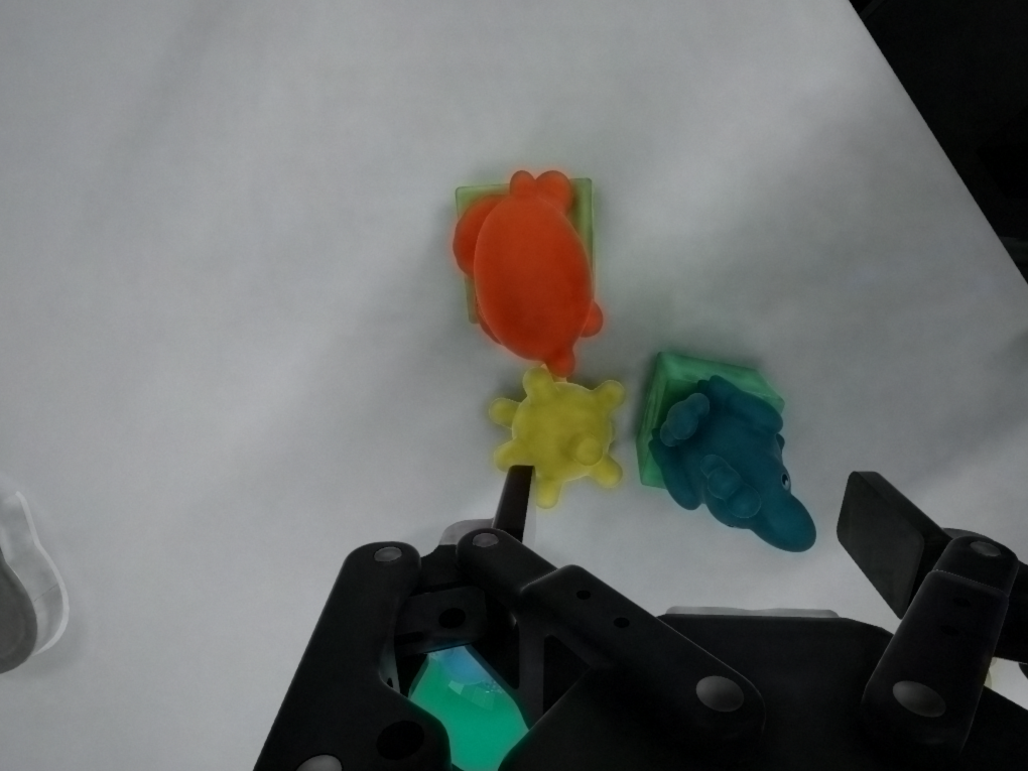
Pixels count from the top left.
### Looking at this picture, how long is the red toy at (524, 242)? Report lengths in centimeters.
Approximately 5.3 centimeters.

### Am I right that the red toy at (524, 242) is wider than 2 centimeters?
Yes.

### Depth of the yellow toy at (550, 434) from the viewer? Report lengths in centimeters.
Approximately 27.1 centimeters.

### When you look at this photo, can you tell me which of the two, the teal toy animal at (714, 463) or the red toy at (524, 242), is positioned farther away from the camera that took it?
The teal toy animal.

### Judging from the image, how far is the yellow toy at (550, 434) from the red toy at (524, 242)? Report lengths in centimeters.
Approximately 11.7 centimeters.

